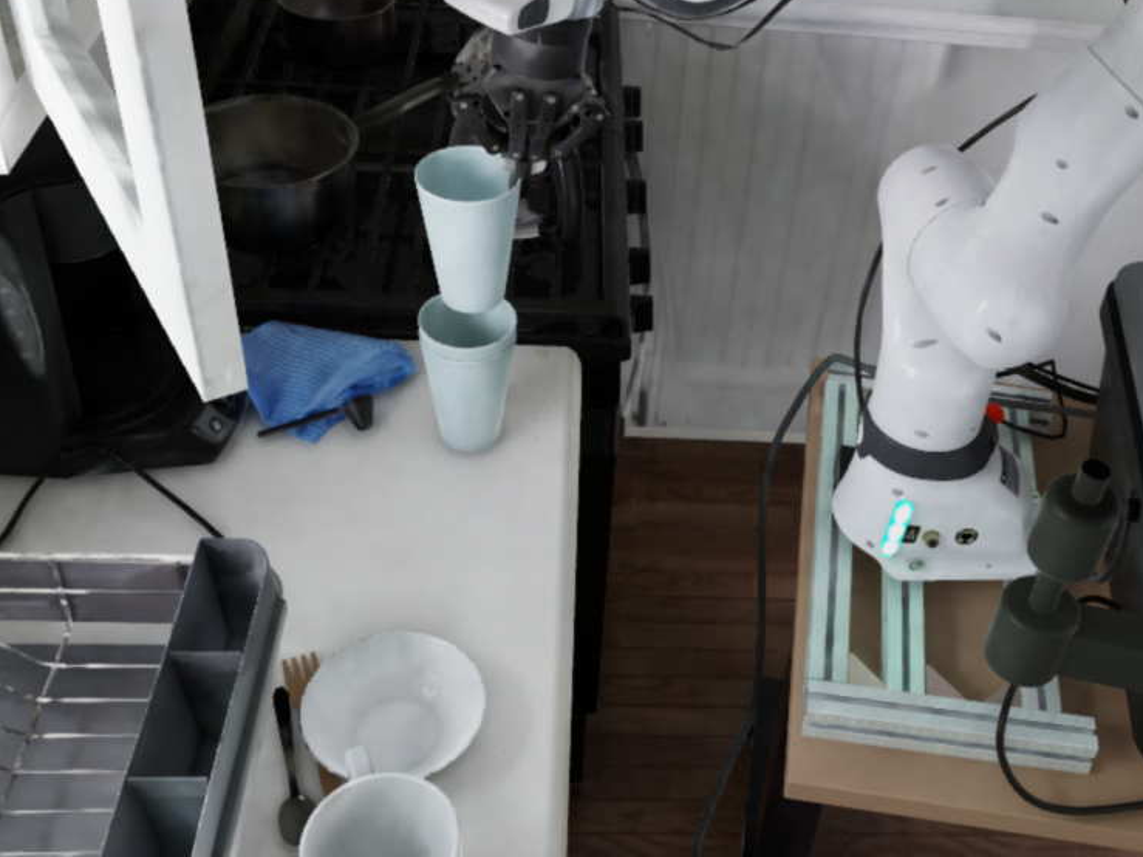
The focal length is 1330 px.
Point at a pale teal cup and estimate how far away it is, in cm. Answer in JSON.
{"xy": [461, 232], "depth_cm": 110.9}
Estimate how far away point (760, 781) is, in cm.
192.3
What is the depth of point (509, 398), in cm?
135.4
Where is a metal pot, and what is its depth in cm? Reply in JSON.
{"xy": [280, 201], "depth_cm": 137.7}
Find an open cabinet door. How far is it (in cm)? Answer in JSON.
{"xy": [122, 107], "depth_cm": 52.7}
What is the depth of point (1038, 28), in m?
2.144
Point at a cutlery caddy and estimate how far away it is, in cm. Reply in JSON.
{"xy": [234, 624], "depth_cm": 102.4}
